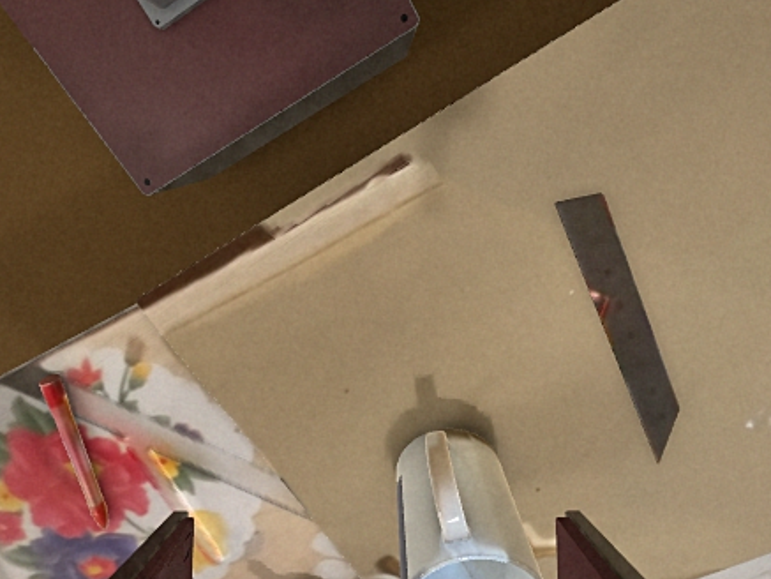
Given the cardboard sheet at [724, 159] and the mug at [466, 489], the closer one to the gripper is the mug.
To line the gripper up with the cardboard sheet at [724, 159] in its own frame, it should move 21.3 cm to the right and 14.0 cm up.
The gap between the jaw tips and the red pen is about 32.6 cm.
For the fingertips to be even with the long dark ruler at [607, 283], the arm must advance 15.8 cm.
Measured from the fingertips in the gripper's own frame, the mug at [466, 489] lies 5.6 cm to the right, 6.5 cm down and 15.3 cm forward.
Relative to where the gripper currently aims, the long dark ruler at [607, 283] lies 15.5 cm to the right and 6.4 cm up.
